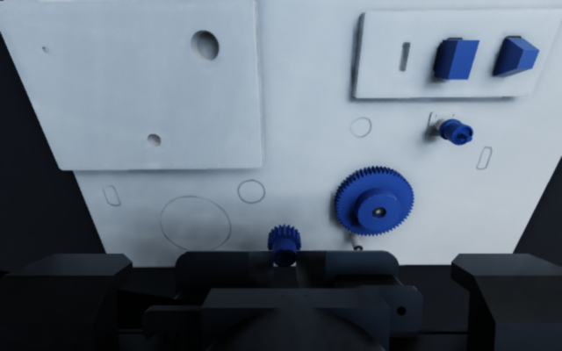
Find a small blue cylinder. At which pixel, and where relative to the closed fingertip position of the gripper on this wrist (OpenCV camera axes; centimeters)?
[456, 128], offset (10.8, -8.3, -0.5)

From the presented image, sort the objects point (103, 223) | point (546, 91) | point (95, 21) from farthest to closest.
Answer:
point (103, 223) > point (546, 91) > point (95, 21)

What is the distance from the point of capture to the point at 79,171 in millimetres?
212

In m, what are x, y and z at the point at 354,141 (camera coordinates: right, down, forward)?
(0.055, -0.026, 0.201)

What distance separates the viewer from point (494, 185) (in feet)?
0.717

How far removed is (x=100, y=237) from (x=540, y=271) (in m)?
0.294

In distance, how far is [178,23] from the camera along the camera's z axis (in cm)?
15.4

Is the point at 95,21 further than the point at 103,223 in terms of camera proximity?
No

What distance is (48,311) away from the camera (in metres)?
0.074

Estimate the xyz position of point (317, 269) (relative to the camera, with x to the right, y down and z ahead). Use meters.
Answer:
(0.016, 0.041, 0.114)

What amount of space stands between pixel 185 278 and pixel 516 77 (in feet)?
0.743

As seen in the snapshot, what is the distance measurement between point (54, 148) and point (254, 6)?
0.169 meters

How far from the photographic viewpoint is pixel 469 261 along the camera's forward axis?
9.2 cm

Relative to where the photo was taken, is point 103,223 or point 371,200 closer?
point 371,200

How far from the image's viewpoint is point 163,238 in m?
0.243

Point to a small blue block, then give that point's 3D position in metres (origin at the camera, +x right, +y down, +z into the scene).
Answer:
(511,59), at (0.137, -0.069, 0.158)

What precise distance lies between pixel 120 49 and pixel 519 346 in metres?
0.221

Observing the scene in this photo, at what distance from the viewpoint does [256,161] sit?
193 mm

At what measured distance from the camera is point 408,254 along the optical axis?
252 millimetres
